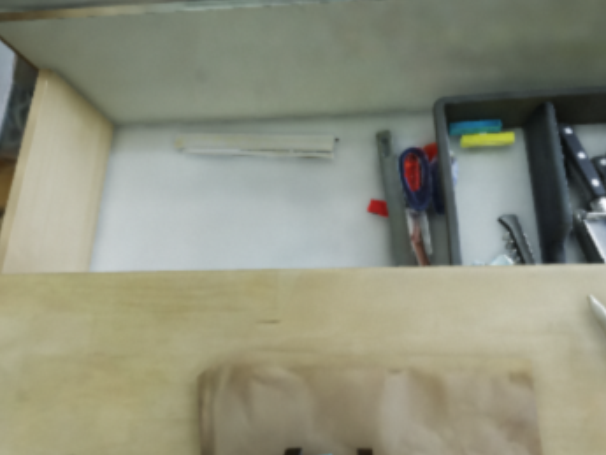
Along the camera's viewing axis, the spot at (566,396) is 15.4 cm out.
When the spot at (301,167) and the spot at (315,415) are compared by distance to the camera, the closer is the spot at (315,415).
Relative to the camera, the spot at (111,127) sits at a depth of 51.2 cm.
